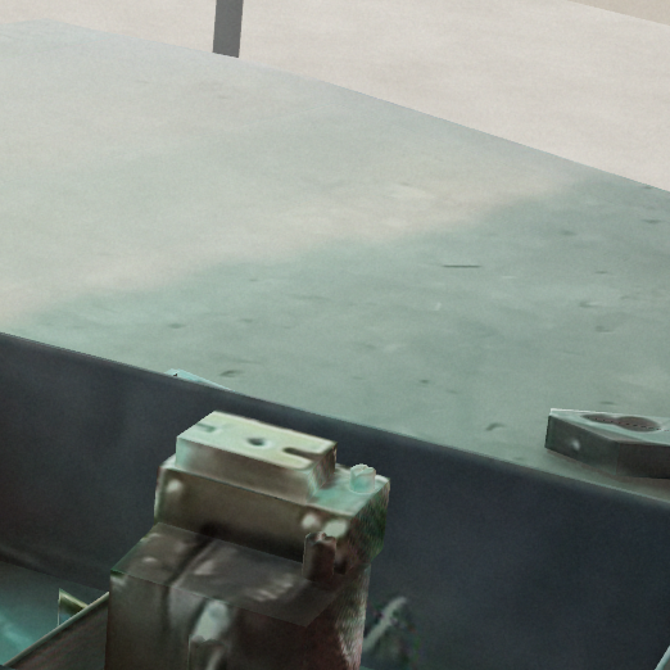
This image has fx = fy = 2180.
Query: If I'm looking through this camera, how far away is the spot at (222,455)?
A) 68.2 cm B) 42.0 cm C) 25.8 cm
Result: B)
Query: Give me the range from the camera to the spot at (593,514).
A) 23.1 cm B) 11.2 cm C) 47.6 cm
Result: C)
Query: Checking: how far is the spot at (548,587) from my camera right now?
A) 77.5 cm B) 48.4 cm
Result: B)
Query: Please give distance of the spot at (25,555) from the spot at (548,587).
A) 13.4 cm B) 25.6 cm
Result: A)
